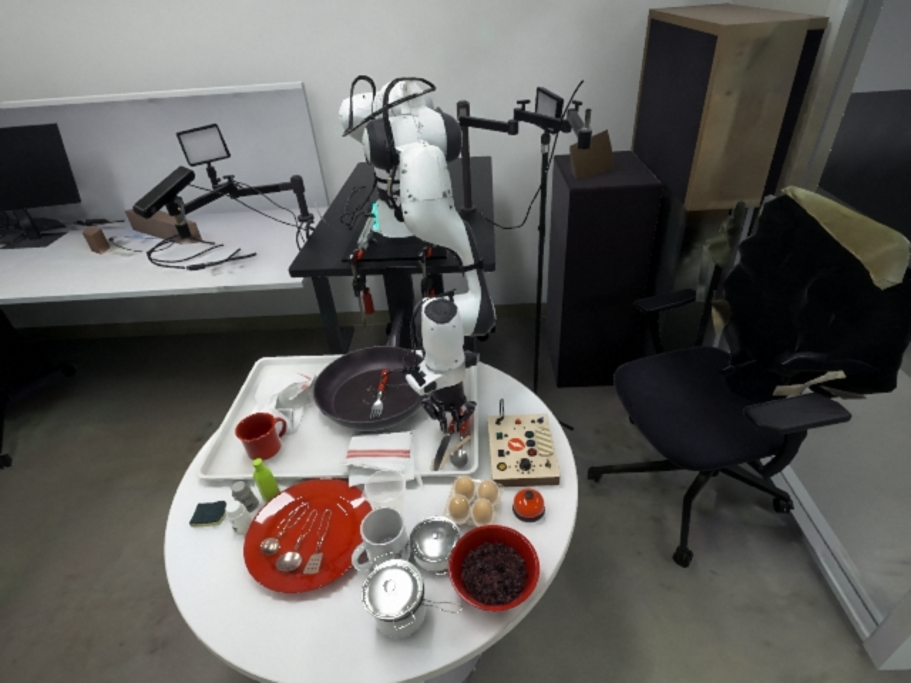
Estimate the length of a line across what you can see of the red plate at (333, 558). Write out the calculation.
Actual size ~ 25.4 cm
Opposite edges: (285, 593), (324, 478)
Apparent size = sqrt((324 - 285)**2 + (593 - 478)**2) = 121 px
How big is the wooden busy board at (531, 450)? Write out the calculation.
Actual size ~ 14.7 cm
Opposite edges: (489, 452), (555, 449)
Apparent size = sqrt((555 - 489)**2 + (452 - 449)**2) = 66 px
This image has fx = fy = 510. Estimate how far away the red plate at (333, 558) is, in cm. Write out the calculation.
Depth = focal length * actual size / apparent size = 510 * 25.4 / 121 = 107.1 cm
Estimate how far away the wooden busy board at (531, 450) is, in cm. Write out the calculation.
Depth = focal length * actual size / apparent size = 510 * 14.7 / 66 = 113.6 cm
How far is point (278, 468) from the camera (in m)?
1.199
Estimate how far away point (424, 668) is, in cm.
84.0
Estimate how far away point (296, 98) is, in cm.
226.8
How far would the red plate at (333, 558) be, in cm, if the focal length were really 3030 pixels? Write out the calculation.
Depth = focal length * actual size / apparent size = 3030 * 25.4 / 121 = 636.0 cm
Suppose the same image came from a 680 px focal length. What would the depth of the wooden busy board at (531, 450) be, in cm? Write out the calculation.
Depth = focal length * actual size / apparent size = 680 * 14.7 / 66 = 151.5 cm
